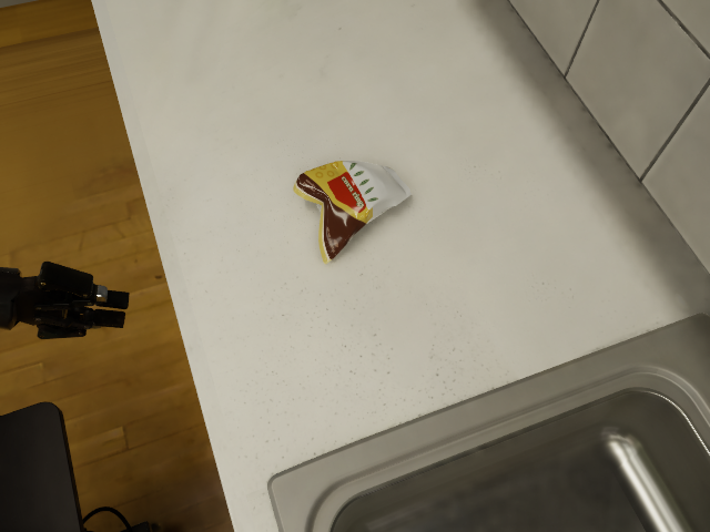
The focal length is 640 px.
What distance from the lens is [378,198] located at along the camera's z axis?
0.78m

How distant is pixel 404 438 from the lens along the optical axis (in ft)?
2.23

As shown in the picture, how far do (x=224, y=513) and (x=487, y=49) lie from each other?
1.12 metres

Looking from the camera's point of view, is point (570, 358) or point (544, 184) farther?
point (544, 184)

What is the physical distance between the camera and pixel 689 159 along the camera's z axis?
2.524 feet

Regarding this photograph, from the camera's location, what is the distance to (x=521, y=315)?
2.497 feet

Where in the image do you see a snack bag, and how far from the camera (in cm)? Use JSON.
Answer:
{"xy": [356, 193], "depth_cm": 78.5}

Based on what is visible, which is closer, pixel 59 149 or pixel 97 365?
pixel 97 365

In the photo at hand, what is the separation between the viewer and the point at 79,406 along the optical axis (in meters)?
1.55

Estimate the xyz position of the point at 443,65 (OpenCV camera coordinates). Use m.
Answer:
(0.132, -0.300, 0.962)

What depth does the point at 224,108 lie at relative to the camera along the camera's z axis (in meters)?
0.90

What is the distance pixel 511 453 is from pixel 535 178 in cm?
35.9

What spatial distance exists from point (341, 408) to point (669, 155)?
51.0 cm

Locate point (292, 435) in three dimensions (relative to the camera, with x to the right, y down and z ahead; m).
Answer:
(-0.066, 0.179, 0.680)

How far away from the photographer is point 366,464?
26.13 inches

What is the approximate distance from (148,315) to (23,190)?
22.48 inches

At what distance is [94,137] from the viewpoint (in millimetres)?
1960

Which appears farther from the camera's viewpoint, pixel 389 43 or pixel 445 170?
pixel 389 43
